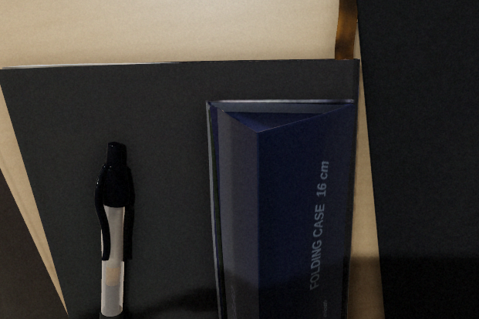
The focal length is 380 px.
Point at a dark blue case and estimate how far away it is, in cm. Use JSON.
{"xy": [289, 215], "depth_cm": 13.0}
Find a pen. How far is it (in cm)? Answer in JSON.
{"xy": [117, 185], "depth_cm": 16.4}
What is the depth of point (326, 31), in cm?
16.6
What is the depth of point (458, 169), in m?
0.183
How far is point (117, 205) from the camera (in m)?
0.167
